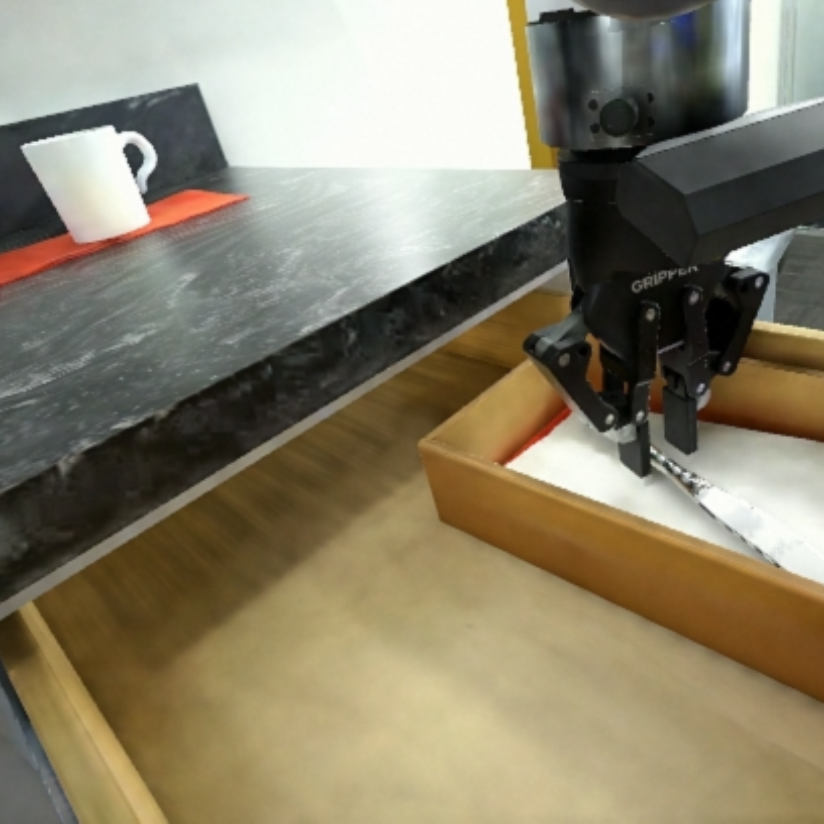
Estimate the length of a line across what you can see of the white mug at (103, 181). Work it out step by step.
Real size ≈ 8.8 cm
Edges: (48, 195), (151, 170)
Apparent size = sqrt((151 - 48)^2 + (195 - 170)^2) = 106 px
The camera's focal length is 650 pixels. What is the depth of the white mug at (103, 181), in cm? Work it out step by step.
Distance = focal length * real size / apparent size = 650 * 8.8 / 106 = 54.0 cm
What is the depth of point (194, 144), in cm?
81.0
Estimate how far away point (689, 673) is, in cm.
28.2
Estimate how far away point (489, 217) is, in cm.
41.5
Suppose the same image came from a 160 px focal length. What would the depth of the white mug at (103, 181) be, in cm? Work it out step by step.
Distance = focal length * real size / apparent size = 160 * 8.8 / 106 = 13.3 cm
